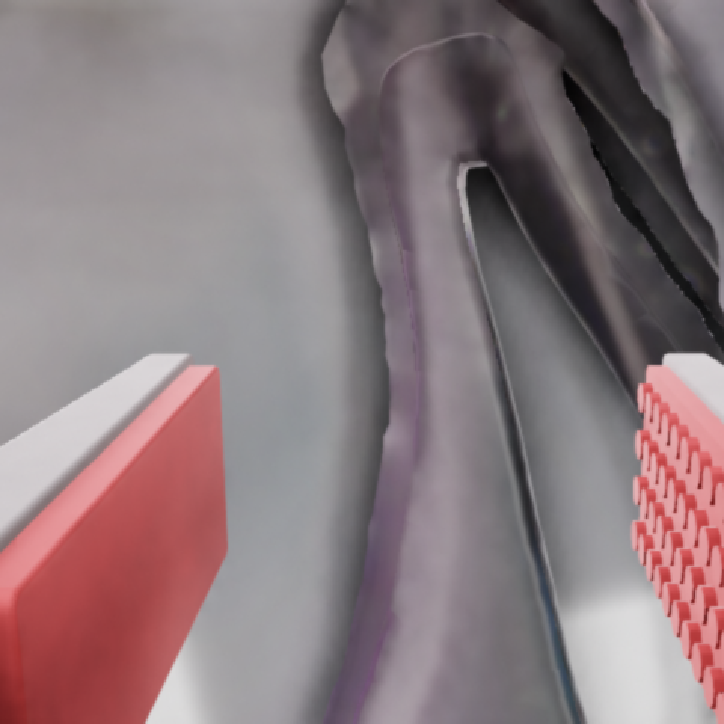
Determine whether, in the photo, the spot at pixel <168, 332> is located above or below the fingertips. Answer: Above
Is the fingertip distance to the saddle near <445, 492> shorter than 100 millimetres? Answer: Yes
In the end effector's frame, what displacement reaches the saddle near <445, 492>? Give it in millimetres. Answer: Right: 3 millimetres; down: 32 millimetres; forward: 79 millimetres
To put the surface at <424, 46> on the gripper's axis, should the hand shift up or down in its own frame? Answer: Up
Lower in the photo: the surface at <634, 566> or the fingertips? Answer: The surface at <634, 566>
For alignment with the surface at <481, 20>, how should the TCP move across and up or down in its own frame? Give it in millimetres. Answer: Right: 9 millimetres; up: 54 millimetres
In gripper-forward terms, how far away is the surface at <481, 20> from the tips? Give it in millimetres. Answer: 91 millimetres
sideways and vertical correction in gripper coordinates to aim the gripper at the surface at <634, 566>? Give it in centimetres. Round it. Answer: Right: 4 centimetres; down: 5 centimetres
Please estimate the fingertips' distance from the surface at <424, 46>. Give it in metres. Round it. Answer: 0.11 metres
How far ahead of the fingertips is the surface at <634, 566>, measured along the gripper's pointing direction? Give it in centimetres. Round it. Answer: 9 centimetres
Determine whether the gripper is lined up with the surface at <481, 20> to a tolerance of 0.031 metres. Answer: No
